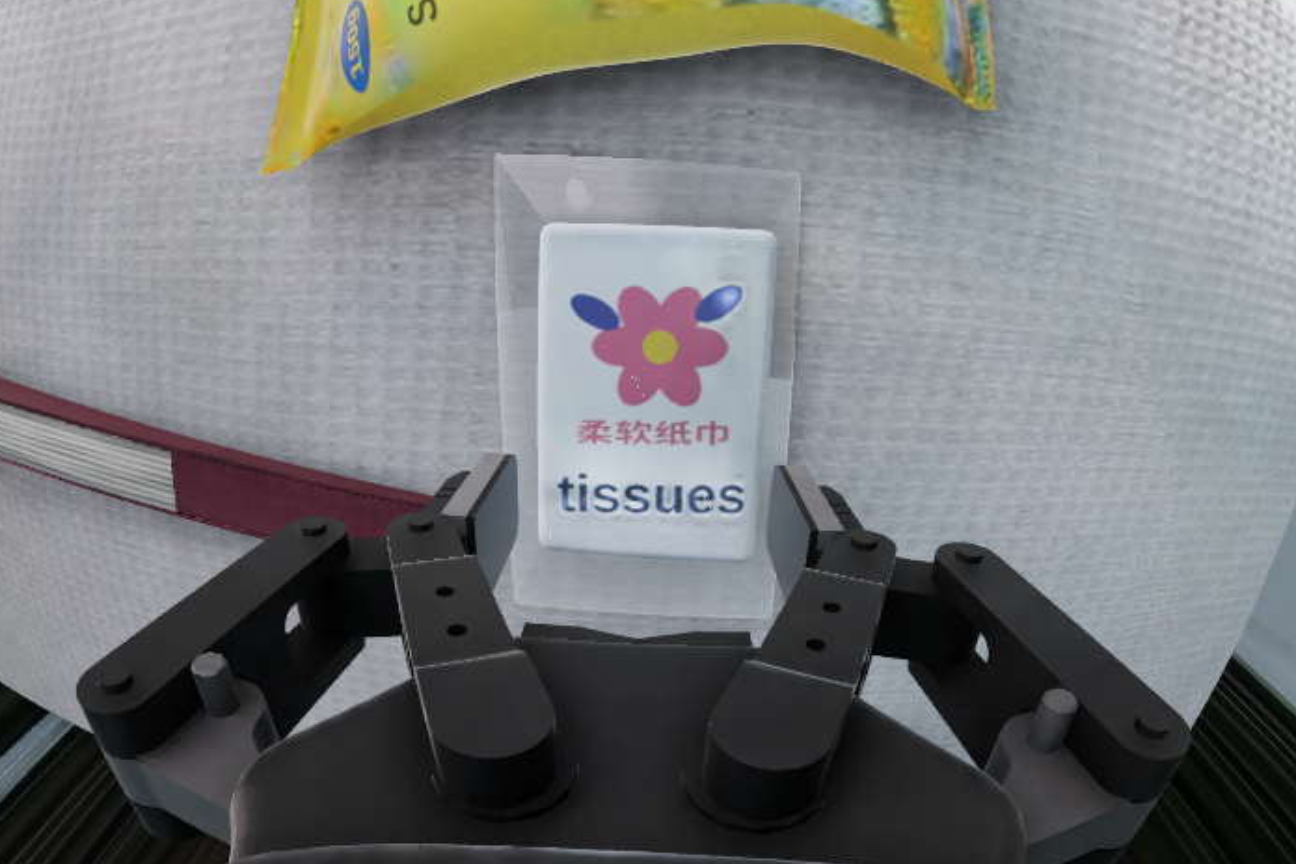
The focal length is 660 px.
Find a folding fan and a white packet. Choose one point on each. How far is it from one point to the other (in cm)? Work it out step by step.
Folding fan: at (222, 485), depth ≈ 21.9 cm
White packet: at (689, 324), depth ≈ 19.1 cm
Difference in the image plane ≈ 18.8 cm
Depth difference = 21.9 − 19.1 = 2.8 cm
Total distance = √(difference in the image plane² + depth difference²) = √(18.8² + 2.8²) = 19.0 cm
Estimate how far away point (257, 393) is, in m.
0.223
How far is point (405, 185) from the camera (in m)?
0.202
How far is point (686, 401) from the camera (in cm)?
19.5
